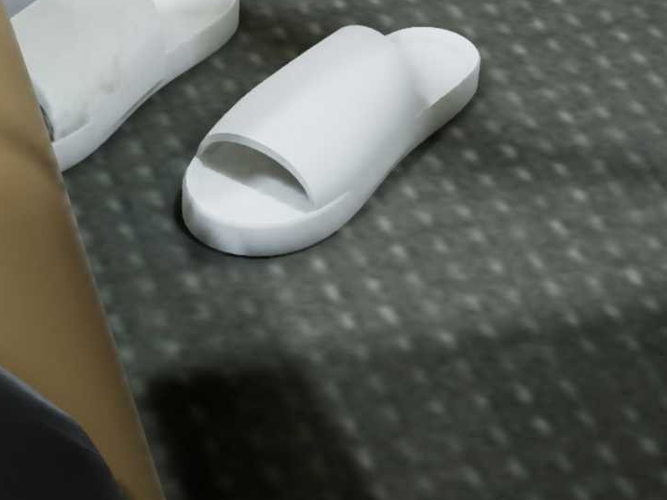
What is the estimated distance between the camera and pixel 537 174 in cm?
140.0

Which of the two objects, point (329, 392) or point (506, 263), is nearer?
point (329, 392)

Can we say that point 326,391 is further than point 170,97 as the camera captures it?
No

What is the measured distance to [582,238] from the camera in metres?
1.348

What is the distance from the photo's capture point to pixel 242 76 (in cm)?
147.1

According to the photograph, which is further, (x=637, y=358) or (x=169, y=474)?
(x=637, y=358)

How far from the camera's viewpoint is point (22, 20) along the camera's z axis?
4.561ft

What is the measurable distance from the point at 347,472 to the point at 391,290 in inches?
6.32

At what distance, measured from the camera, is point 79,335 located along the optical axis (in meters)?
0.554

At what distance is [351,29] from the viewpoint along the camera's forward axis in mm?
1383

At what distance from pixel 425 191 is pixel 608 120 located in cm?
15.3

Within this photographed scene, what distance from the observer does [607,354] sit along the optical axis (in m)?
1.260

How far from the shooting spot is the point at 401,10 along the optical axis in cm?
155.1

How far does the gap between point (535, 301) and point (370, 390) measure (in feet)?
0.428

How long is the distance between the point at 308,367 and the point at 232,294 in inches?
3.03

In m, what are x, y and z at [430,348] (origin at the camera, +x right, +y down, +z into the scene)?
(0.055, 0.056, 1.255)

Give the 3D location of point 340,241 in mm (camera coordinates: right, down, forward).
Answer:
(4, -5, 1332)

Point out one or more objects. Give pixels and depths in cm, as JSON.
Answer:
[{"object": "slipper", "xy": [255, 193], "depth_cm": 133.3}]
